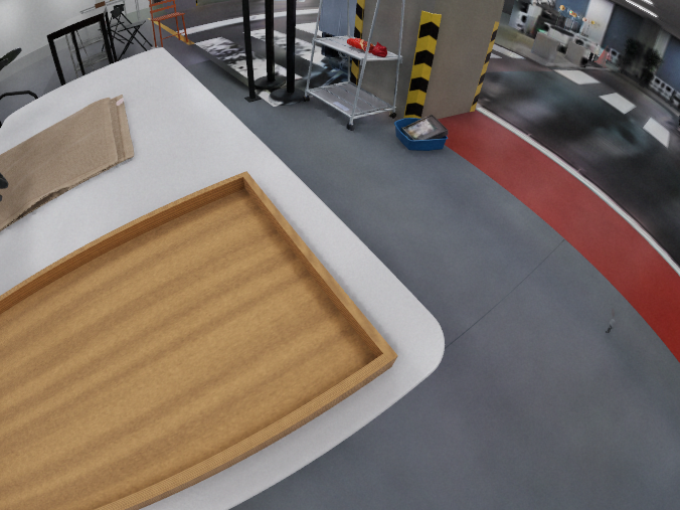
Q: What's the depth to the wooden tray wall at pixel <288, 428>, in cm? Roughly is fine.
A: 20 cm
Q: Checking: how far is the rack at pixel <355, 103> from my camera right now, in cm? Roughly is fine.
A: 187 cm
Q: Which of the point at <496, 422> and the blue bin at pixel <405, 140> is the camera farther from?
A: The blue bin at pixel <405, 140>
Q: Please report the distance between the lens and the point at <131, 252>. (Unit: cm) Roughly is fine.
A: 30 cm
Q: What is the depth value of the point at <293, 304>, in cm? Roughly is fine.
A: 28 cm
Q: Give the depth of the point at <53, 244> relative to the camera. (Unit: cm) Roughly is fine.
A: 31 cm
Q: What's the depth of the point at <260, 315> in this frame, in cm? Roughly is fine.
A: 27 cm
